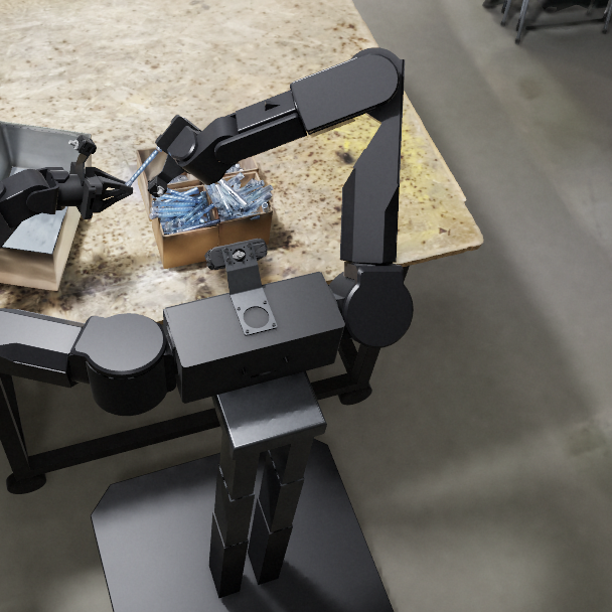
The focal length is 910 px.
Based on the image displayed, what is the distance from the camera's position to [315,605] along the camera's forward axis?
212.7 cm

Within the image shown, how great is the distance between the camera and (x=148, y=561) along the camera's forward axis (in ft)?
7.027

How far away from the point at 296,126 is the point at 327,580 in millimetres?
1171

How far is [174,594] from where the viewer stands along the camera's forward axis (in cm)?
210.7

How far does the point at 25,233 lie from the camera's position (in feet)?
6.139

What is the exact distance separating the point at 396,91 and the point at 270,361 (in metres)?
0.463

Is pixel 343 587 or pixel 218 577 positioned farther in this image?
pixel 343 587

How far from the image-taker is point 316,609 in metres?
2.123

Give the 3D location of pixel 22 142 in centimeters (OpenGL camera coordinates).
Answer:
(-58.6, 33.9, -189.8)

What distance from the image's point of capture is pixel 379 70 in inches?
55.07

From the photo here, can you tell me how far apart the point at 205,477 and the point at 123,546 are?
0.251 m

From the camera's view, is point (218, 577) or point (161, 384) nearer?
point (161, 384)

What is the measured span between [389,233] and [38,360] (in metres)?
0.574

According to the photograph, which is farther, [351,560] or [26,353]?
[351,560]

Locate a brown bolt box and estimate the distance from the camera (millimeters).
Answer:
(179, 246), 1811 millimeters

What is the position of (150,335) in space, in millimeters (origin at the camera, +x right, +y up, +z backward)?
(-232, -44, -1374)

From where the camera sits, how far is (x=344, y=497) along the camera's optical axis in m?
2.277

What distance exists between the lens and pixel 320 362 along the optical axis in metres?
1.493
